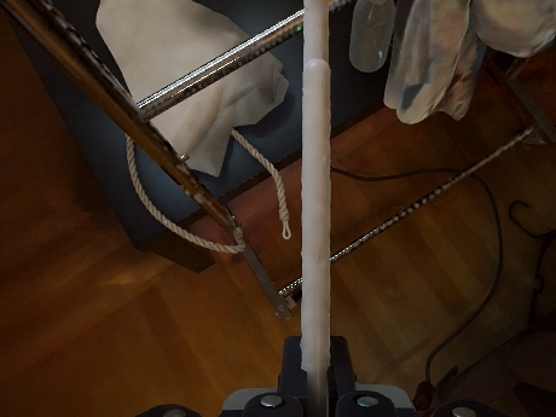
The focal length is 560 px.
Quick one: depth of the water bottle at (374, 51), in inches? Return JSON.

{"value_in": 32}

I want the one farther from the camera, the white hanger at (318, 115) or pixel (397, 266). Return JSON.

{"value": "pixel (397, 266)"}

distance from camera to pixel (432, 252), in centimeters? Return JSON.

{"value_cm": 129}

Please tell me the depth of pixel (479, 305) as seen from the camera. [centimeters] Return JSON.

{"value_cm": 126}

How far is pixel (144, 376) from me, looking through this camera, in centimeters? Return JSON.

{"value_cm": 128}

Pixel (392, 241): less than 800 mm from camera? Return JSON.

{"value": false}

